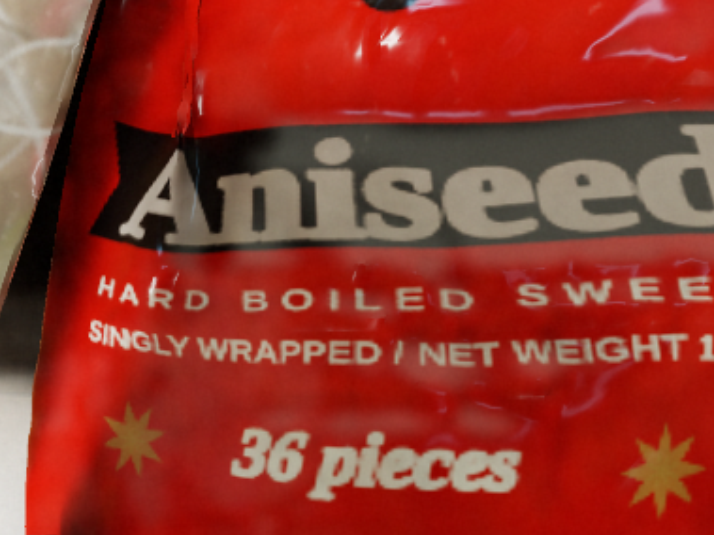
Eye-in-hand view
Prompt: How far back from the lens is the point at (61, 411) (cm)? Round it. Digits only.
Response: 10

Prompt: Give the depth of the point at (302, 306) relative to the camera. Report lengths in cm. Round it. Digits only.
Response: 8

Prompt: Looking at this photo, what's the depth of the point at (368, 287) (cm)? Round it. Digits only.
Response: 8

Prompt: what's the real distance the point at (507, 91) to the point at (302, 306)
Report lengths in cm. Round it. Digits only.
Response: 3

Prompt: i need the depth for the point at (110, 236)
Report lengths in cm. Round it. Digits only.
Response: 10

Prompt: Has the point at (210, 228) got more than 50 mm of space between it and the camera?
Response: Yes

